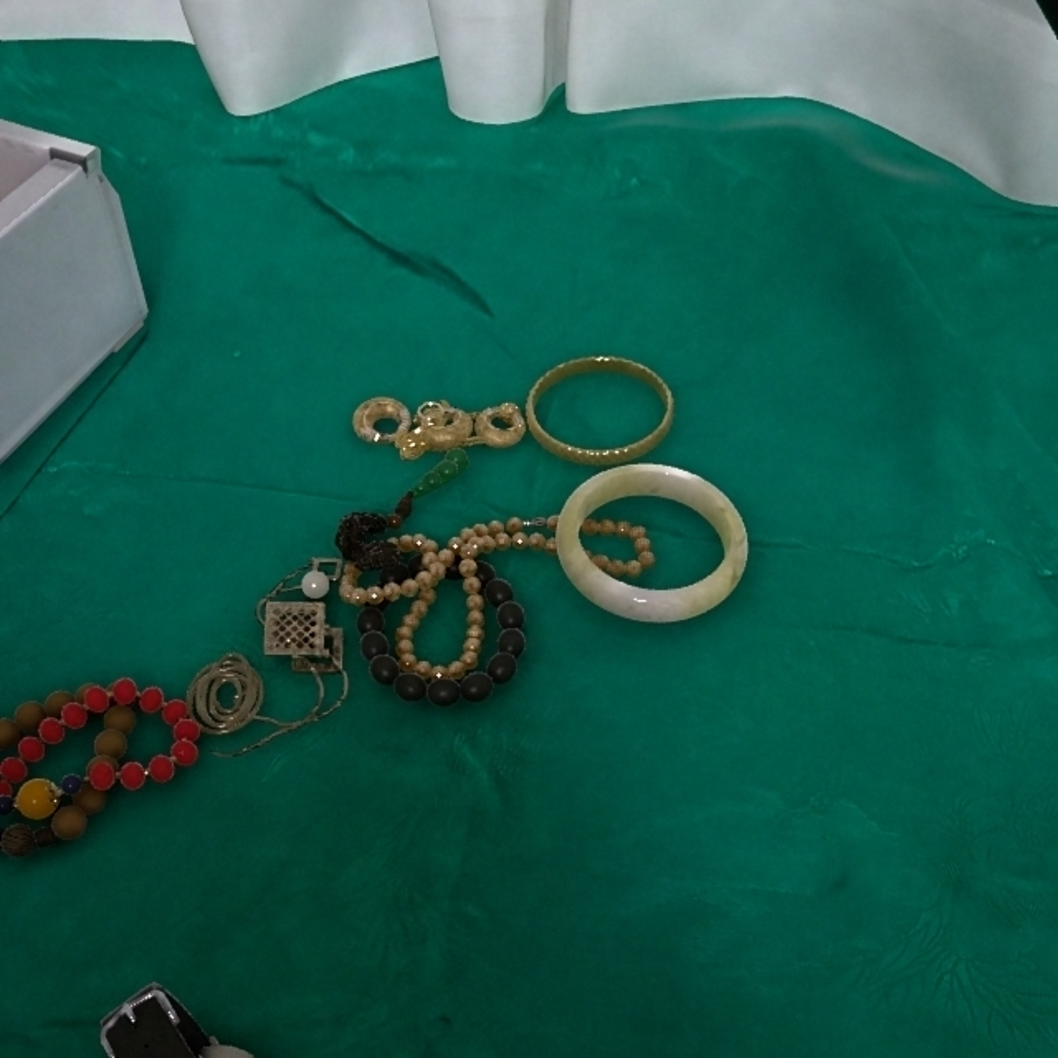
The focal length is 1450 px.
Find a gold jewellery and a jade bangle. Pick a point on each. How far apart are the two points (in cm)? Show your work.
Gold jewellery: at (460, 427), depth ≈ 66.4 cm
Jade bangle: at (706, 501), depth ≈ 62.0 cm
Difference across the image ≈ 11.3 cm
Depth difference = 66.4 − 62.0 = 4.4 cm
Straight-line distance = √(difference across the image² + depth difference²) = √(11.3² + 4.4²) = 12.1 cm
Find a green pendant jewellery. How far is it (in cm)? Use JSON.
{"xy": [389, 552], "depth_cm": 60.0}
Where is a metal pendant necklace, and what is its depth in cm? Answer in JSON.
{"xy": [202, 685], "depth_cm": 57.4}
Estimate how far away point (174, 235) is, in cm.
78.4
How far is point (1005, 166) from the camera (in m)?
0.759
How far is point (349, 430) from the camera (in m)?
0.679
